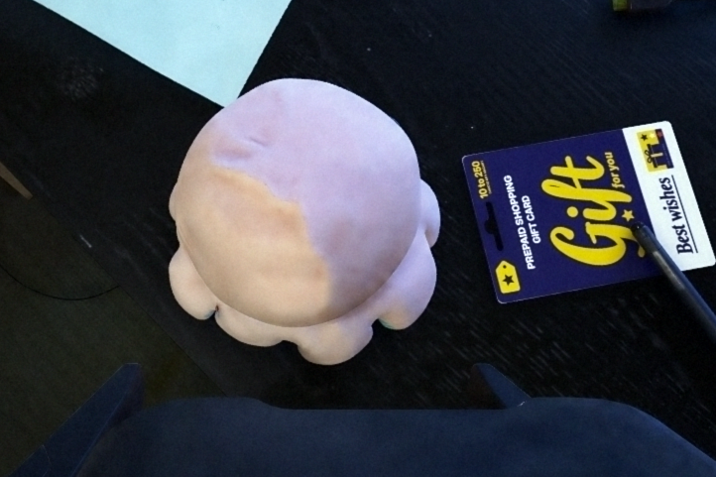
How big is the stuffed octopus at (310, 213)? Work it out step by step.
Actual span ≈ 13.0 cm
Edges: (272, 345), (346, 90)
Span in pixels = √((346 − 272)² + (345 − 90)²) = 266 px
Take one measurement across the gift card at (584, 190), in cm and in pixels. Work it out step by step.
Actual span ≈ 9.2 cm
Edges: (574, 136), (602, 285)
Span in pixels = √((602 − 574)² + (285 − 136)²) = 152 px
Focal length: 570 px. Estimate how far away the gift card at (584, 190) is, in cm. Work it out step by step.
Depth = focal length × actual span / span in pixels = 570 × 9.2 / 152 = 34.5 cm
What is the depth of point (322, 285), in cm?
22.2
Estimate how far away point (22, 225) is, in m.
1.088
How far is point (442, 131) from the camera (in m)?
0.355
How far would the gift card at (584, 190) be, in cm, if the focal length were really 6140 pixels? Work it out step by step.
Depth = focal length × actual span / span in pixels = 6140 × 9.2 / 152 = 371.6 cm
